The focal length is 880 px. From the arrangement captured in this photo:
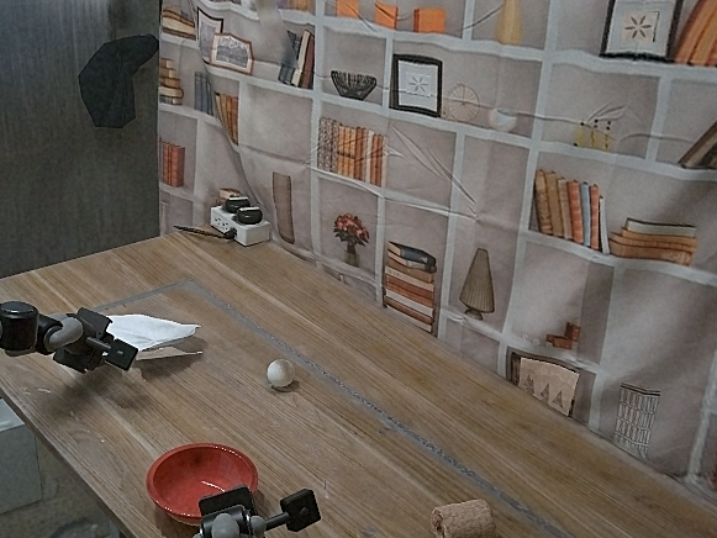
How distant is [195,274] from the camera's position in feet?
6.174

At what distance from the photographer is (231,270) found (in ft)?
6.270

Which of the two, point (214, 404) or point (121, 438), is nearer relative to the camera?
point (121, 438)

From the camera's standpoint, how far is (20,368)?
5.000 ft

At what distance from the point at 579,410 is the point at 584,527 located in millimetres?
279

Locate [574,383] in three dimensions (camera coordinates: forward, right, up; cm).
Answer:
(152.9, 37.6, -19.9)

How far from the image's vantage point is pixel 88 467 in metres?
1.316

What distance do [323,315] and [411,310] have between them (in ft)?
0.582

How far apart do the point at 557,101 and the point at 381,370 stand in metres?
0.565

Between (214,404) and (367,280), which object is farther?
(367,280)

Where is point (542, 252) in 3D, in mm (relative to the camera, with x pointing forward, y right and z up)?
(1519, 316, 28)

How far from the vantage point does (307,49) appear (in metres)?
1.773

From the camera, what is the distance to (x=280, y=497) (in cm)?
129.5

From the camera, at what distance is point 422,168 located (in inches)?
64.82

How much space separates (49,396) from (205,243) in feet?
2.103

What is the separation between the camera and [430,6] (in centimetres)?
154.4

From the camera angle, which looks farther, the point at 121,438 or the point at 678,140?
the point at 121,438

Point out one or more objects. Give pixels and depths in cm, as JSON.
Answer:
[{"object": "brown cylinder", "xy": [448, 525], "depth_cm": 119.6}, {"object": "white power strip", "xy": [228, 225], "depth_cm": 203.7}]
